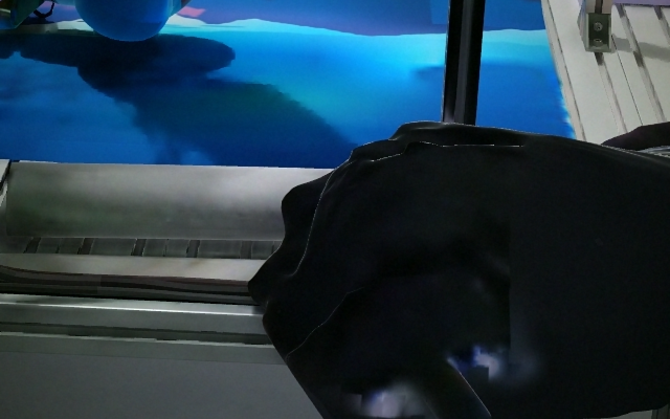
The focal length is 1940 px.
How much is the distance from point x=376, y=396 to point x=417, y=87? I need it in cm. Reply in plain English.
They're about 61 cm apart.

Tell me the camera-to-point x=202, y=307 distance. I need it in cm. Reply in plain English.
Around 155 cm.

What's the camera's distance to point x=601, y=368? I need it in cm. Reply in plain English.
Somewhere near 149 cm.

